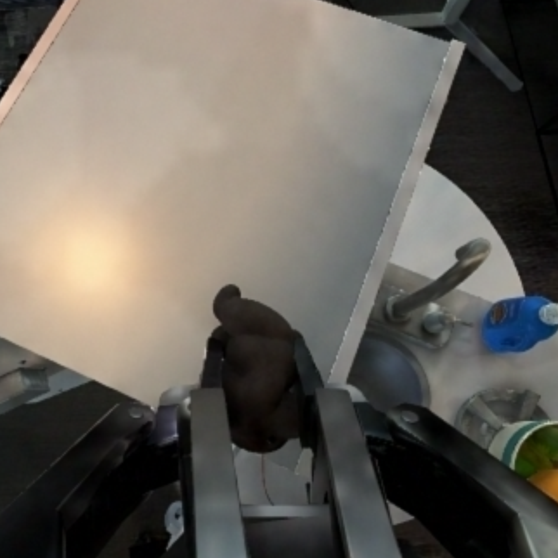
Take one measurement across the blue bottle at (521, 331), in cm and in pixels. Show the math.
True size ≈ 6.9 cm
Endpoints: (521, 296), (521, 351)
Size in the image = 351 - 296 = 55 px
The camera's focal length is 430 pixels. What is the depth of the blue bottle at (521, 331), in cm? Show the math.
Distance from the camera = focal length · true size / size in the image = 430 · 6.9 / 55 = 53.9 cm
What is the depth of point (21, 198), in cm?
25.1
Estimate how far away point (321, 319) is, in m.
0.23
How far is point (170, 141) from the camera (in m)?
0.26
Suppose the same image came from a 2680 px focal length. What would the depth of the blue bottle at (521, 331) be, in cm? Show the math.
Distance from the camera = focal length · true size / size in the image = 2680 · 6.9 / 55 = 336.2 cm
